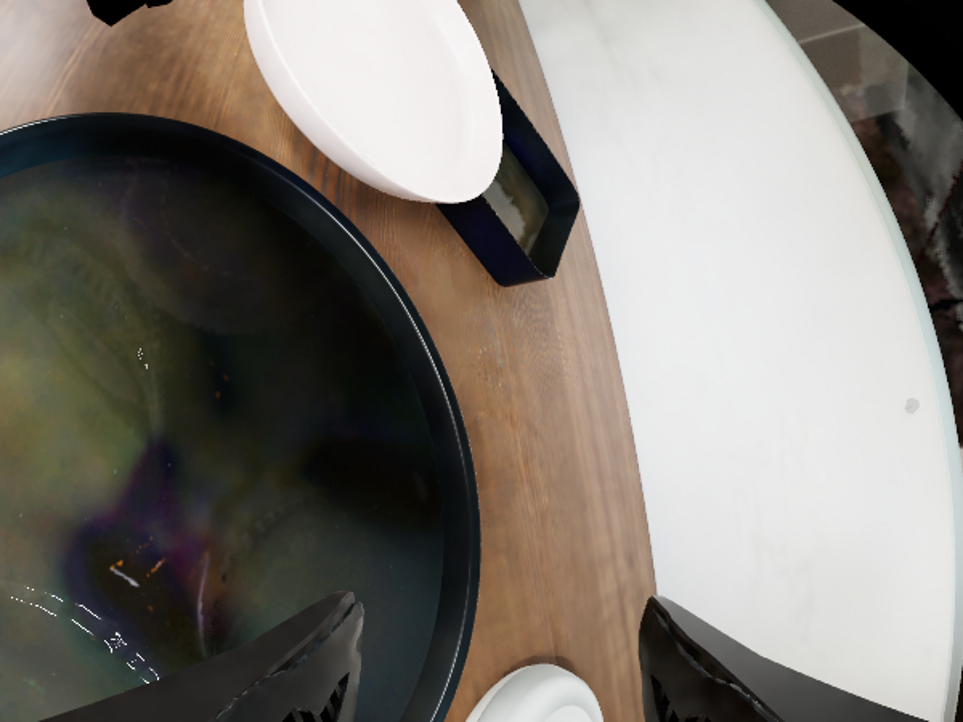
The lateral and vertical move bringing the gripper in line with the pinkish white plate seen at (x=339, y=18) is eight centimetres left and twenty centimetres up.
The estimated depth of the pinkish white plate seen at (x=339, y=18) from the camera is sixteen centimetres.
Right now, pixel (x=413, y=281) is twenty-six centimetres from the gripper tips.
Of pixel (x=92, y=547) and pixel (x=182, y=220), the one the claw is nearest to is pixel (x=92, y=547).
